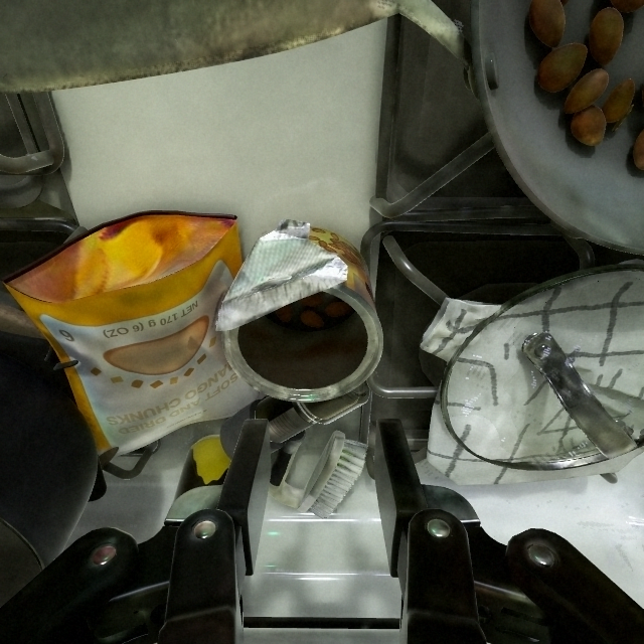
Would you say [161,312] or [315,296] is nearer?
[161,312]

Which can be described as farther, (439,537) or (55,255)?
(55,255)

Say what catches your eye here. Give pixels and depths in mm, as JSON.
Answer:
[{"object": "almond", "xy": [539, 20], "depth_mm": 160}, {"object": "grate", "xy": [437, 227], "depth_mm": 257}, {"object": "open can", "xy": [308, 364], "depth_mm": 277}, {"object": "glass lid", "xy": [565, 376], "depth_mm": 236}]

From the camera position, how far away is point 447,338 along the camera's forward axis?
0.813 feet

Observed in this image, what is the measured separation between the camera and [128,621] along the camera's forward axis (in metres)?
0.084

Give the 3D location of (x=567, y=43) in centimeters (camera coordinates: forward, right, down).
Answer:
(17.2, 9.7, -11.0)

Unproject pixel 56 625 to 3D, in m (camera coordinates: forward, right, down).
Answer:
(0.072, -0.044, 0.050)

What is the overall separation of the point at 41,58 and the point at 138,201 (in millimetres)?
144

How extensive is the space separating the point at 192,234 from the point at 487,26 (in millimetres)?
161

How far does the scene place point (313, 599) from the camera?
36.1cm

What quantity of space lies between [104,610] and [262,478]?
47 mm

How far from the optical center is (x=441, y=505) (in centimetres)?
10.2

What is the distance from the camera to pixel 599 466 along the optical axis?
322mm

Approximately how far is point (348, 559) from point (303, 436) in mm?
123

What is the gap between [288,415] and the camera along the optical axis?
1.000 feet

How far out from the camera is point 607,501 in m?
0.407

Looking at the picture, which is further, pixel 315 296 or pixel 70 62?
pixel 315 296

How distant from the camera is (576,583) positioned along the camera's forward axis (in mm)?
78
